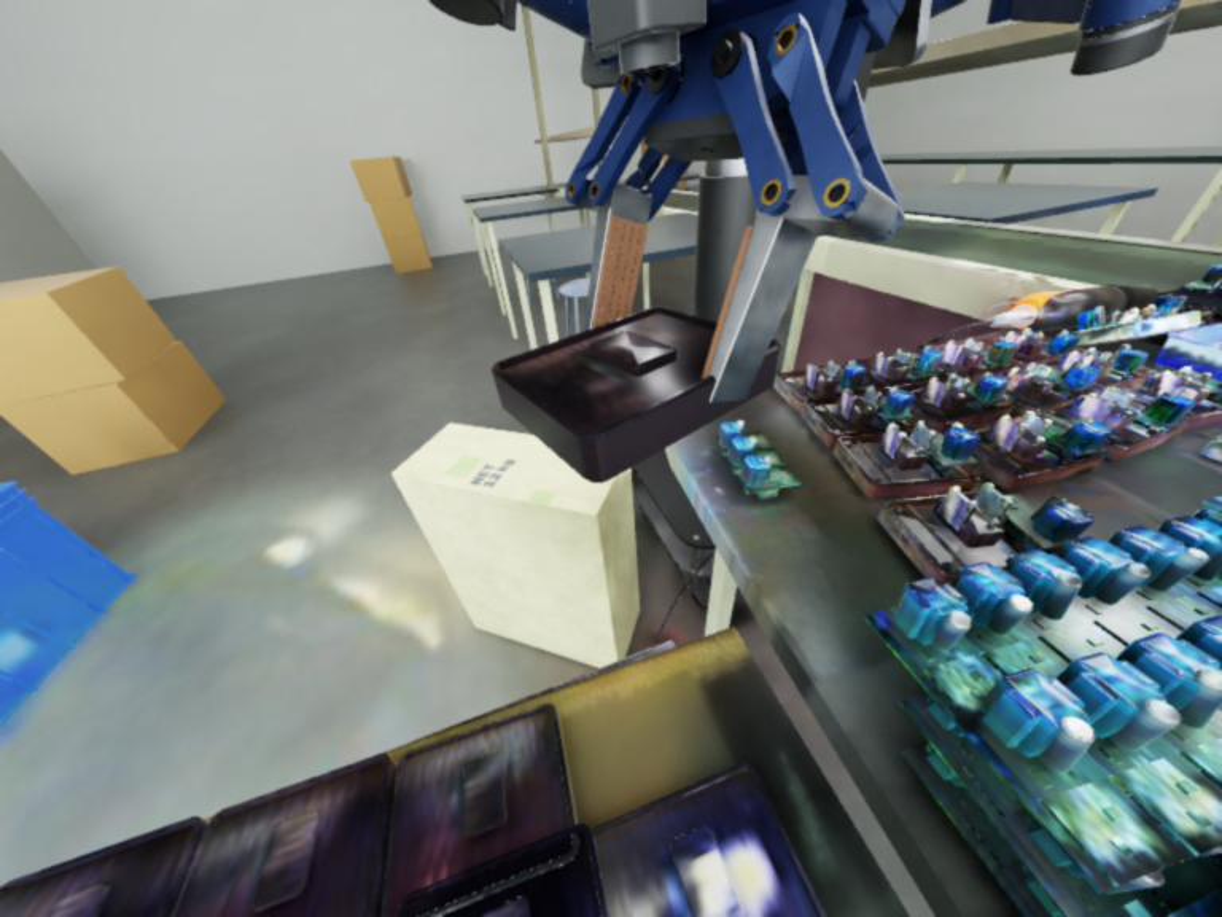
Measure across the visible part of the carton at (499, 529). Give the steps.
Physical span ≈ 53.0 cm
Opposite edges: (406, 499), (637, 575)
Apparent span = √((637 - 406)² + (575 - 499)²) = 243 px
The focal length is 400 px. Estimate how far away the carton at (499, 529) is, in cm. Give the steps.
Depth = focal length × physical span / apparent span = 400 × 53.0 / 243 = 87.2 cm
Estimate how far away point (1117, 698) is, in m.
0.14
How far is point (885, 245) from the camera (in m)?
1.12
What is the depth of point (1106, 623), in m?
0.18
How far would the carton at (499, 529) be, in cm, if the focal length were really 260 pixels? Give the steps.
Depth = focal length × physical span / apparent span = 260 × 53.0 / 243 = 56.7 cm
